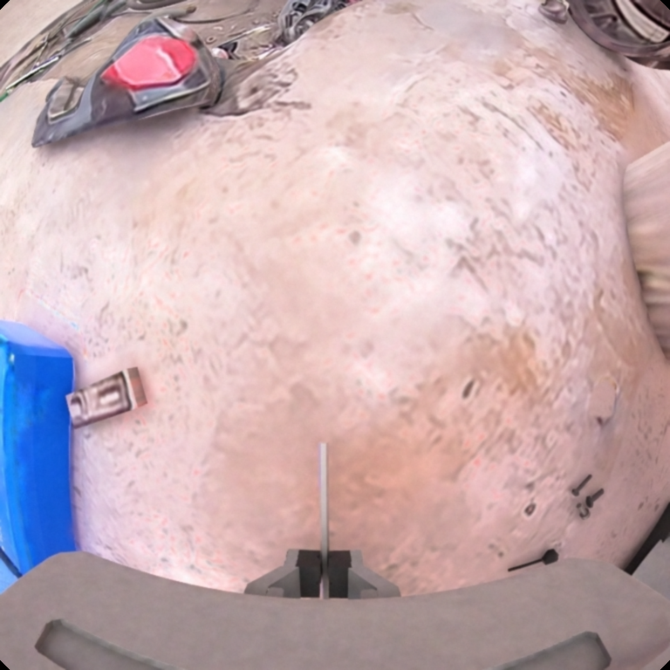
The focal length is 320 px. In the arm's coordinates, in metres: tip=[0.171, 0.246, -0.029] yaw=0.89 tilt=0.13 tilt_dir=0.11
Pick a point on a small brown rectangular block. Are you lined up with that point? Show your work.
Small brown rectangular block: at (97, 394)
Spot straight below the gripper: (320, 515)
Error right in the image ≈ -0.147 m
Error up in the image ≈ 0.065 m
Image right, in the arm's axes = (cos(yaw), sin(yaw)) = (cos(0.89), sin(0.89)) = (0.629, 0.777)
Image up, in the arm's axes = (-sin(yaw), cos(yaw)) = (-0.777, 0.629)
Move = error right × image right + error up × image up = -0.147 × (0.629, 0.777) + 0.065 × (-0.777, 0.629) = (-0.143, -0.073) m
Goal = tip + move = (0.171, 0.246) + (-0.143, -0.073) = (0.028, 0.173) m
Distance to move = √((-0.143)² + (-0.073)²) = 0.161 m
Lined up (within 0.02 m)? 0.161 ≥ 0.02, so no
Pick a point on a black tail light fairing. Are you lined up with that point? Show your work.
Black tail light fairing: at (175, 73)
Spot straight below the gripper: (320, 515)
Error right in the image ≈ -0.128 m
Error up in the image ≈ 0.335 m
Image right, in the arm's axes = (cos(yaw), sin(yaw)) = (cos(0.89), sin(0.89)) = (0.629, 0.777)
Image up, in the arm's axes = (-sin(yaw), cos(yaw)) = (-0.777, 0.629)
Move = error right × image right + error up × image up = -0.128 × (0.629, 0.777) + 0.335 × (-0.777, 0.629) = (-0.341, 0.111) m
Goal = tip + move = (0.171, 0.246) + (-0.341, 0.111) = (-0.170, 0.357) m
Distance to move = √((-0.341)² + 0.111²) = 0.359 m
Lined up (within 0.02 m)? 0.359 ≥ 0.02, so no
